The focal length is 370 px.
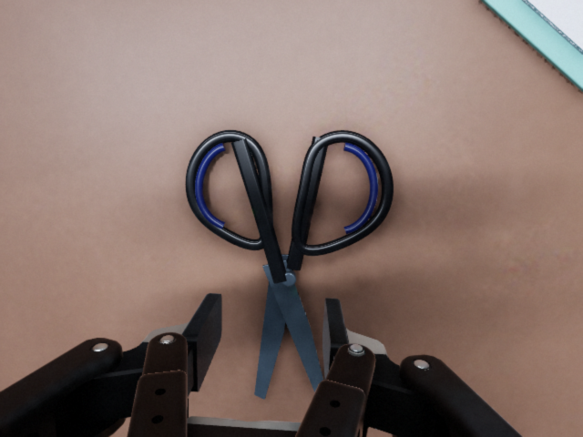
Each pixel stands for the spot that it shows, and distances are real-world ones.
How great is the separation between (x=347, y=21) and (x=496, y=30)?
0.071 metres

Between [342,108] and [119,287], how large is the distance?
160mm

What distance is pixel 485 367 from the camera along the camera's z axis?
222 millimetres

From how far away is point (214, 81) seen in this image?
0.621 ft

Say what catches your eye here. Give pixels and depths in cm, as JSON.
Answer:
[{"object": "black scissors", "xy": [284, 308], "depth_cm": 21.2}]

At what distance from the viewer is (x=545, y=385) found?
0.732ft

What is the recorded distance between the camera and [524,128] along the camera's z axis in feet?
0.623

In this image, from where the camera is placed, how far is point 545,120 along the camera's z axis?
0.189 m

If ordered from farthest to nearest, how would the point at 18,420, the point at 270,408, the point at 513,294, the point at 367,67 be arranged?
1. the point at 270,408
2. the point at 513,294
3. the point at 367,67
4. the point at 18,420

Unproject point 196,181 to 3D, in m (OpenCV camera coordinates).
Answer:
(-0.049, -0.019, 0.194)

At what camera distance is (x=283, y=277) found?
0.204 metres

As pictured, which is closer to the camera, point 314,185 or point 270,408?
point 314,185

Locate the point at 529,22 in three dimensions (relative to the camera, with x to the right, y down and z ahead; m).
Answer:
(0.112, -0.092, 0.175)

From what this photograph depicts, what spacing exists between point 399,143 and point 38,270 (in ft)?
0.704

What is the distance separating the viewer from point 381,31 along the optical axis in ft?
0.595

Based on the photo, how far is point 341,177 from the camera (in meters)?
0.198

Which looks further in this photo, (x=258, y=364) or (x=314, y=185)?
(x=258, y=364)

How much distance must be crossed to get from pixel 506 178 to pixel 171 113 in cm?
17.8
